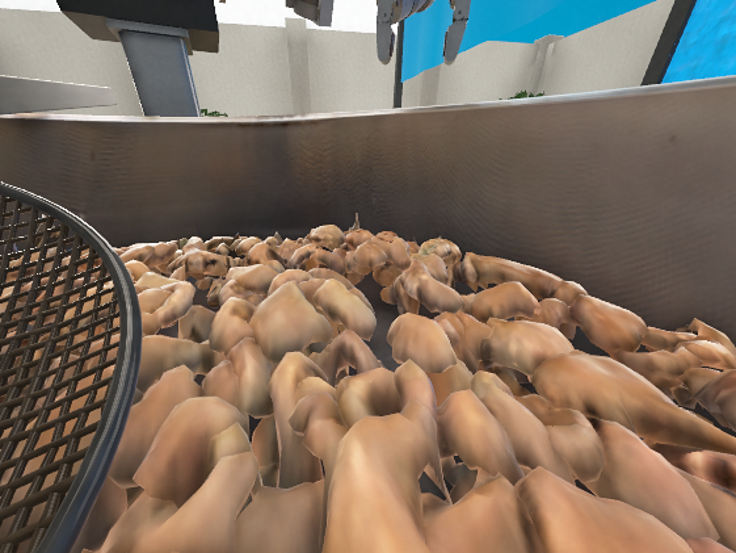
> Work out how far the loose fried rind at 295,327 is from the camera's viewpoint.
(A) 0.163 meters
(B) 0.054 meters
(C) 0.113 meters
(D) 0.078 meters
C
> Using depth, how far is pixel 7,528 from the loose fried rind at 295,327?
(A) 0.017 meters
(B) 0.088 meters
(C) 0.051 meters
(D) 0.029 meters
B
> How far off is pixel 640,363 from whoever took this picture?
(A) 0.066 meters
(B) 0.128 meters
B
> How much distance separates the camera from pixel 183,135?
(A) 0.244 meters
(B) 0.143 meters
A
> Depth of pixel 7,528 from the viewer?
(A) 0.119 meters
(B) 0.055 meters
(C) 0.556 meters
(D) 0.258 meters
B
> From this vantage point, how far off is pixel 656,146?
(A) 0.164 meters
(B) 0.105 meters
A
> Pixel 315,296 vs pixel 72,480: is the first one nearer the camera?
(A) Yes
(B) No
B
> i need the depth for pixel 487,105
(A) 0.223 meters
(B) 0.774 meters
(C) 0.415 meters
A
